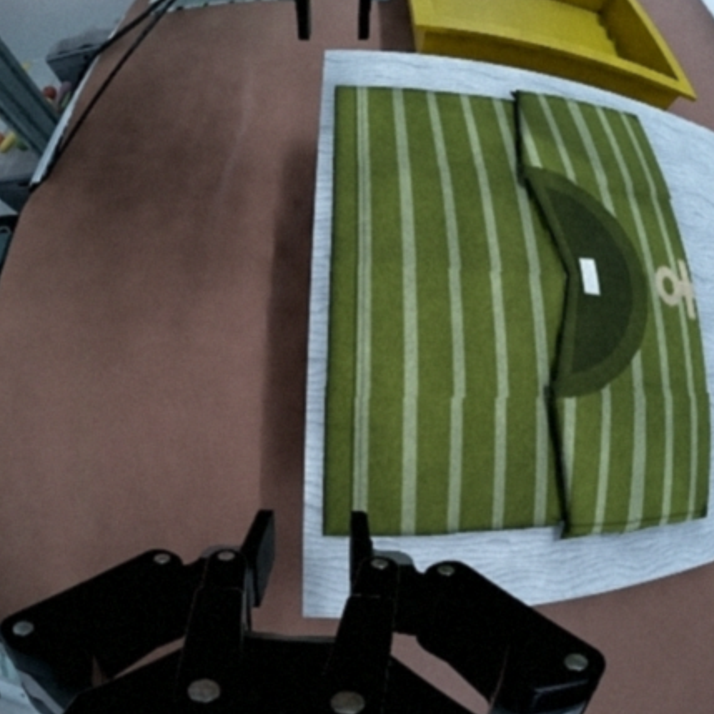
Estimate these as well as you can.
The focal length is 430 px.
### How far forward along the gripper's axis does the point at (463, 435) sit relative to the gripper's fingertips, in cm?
6.5

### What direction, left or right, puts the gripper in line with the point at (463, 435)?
right

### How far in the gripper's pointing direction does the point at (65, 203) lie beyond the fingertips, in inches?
8.9

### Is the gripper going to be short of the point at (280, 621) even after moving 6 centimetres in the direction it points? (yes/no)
Yes.

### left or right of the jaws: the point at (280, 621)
left

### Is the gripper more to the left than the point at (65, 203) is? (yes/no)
No.

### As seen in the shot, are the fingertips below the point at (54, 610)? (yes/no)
No.

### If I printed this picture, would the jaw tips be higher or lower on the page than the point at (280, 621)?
Higher.

